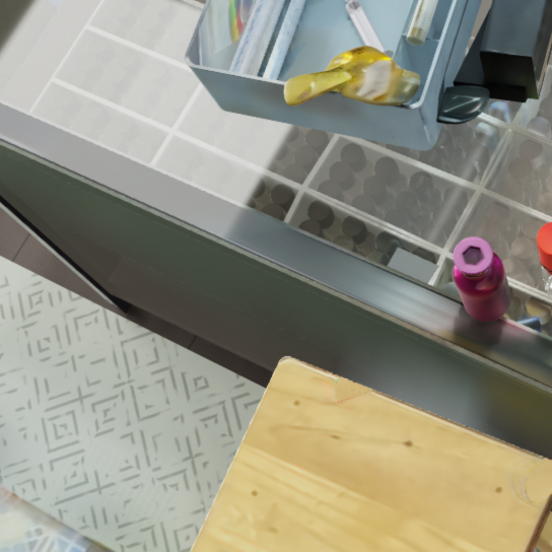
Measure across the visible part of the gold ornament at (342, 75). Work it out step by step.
Physical size ≈ 11.9 cm
Edge pixels: (296, 76), (418, 75)
Size in the image = √((418 − 296)² + (76 − 75)²) = 122 px
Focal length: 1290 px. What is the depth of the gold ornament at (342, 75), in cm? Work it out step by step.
Depth = focal length × physical size ÷ size in the image = 1290 × 11.9 ÷ 122 = 125.8 cm
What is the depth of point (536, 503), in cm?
121.8
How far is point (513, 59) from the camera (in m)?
1.243
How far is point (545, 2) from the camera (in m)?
1.251
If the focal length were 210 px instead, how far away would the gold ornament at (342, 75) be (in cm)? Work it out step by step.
Depth = focal length × physical size ÷ size in the image = 210 × 11.9 ÷ 122 = 20.5 cm
